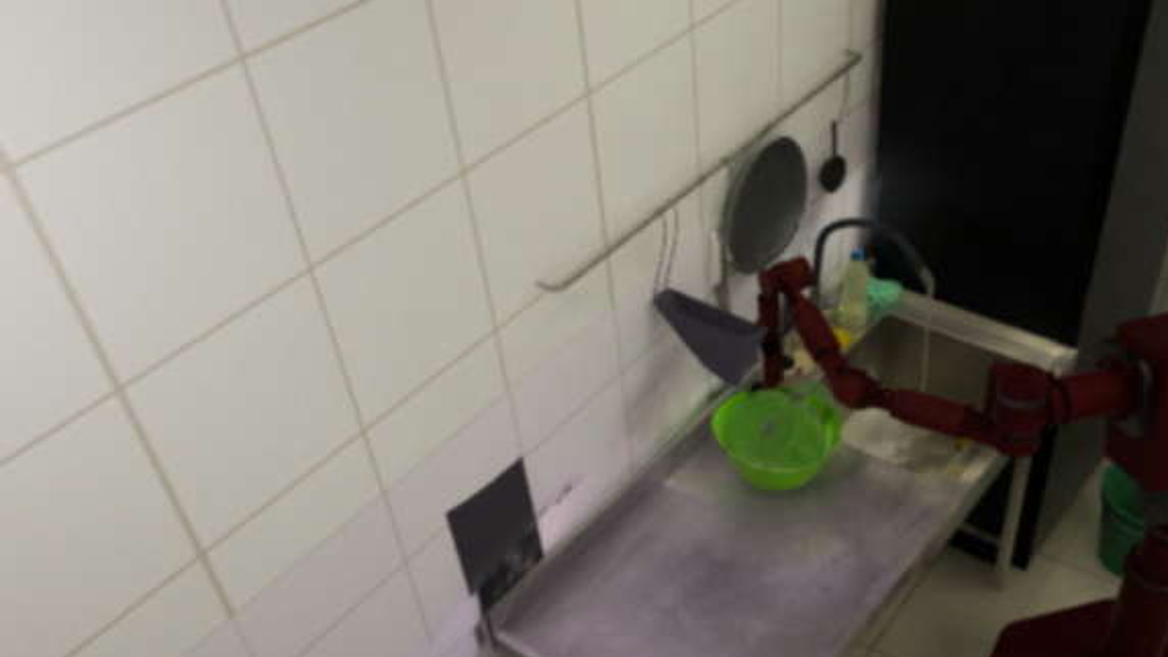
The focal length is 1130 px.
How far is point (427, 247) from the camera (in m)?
1.73
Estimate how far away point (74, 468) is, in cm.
137.1
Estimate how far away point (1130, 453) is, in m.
2.24
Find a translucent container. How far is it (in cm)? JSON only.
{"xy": [811, 437], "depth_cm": 244.0}
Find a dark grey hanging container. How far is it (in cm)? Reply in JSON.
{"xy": [727, 335], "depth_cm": 219.0}
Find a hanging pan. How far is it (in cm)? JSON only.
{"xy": [766, 192], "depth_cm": 252.1}
